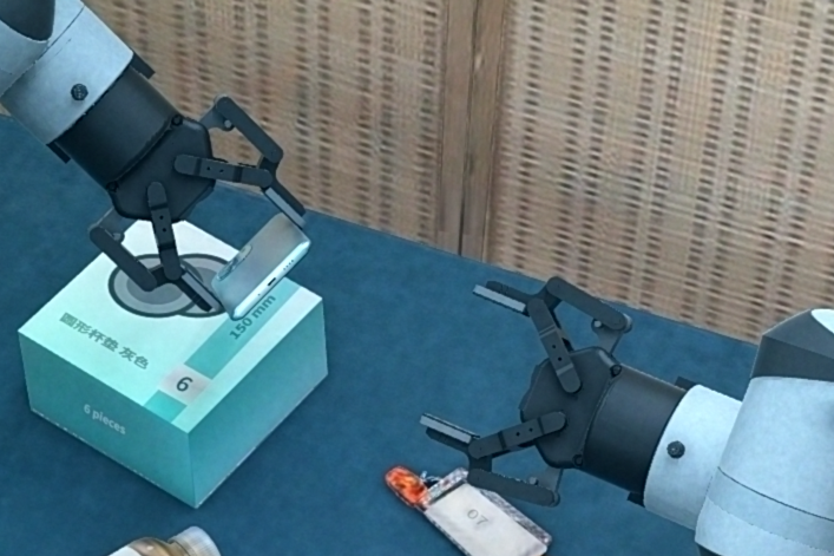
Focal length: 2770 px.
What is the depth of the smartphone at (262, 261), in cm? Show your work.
Physical span ≈ 7.4 cm
Edge pixels: (221, 303), (298, 227)
Apparent span = √((298 - 221)² + (303 - 227)²) = 108 px
Depth = focal length × physical span / apparent span = 2770 × 7.4 / 108 = 189.8 cm
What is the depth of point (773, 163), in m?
2.520
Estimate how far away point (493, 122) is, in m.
2.593
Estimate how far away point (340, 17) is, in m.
2.557
